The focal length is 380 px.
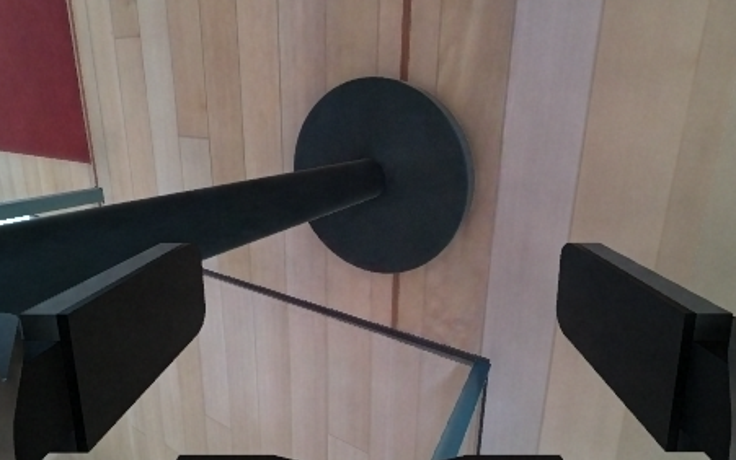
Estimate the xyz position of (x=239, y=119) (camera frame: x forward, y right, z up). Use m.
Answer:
(0.759, -0.258, 0.225)

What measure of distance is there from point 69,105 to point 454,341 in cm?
117.7

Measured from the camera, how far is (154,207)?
0.290m

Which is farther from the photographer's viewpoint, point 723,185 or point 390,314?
point 390,314

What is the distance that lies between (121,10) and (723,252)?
1195 mm

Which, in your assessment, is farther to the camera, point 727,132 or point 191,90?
point 191,90

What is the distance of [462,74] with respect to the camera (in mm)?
518

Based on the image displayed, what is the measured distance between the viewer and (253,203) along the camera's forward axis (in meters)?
0.358

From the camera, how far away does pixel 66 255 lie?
0.237 meters

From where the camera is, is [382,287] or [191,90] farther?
[191,90]

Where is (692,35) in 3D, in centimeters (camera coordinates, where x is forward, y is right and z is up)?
(38.4, 36.1, 21.7)

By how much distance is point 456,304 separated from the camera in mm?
626

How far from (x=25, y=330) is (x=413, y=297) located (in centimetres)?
62.9

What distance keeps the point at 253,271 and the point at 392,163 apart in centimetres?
45.0

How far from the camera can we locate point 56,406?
0.187 ft

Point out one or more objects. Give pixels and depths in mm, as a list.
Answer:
- red carpet (22, 10): 1060 mm

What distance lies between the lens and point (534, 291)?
555 mm

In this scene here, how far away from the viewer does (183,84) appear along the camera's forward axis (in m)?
0.813
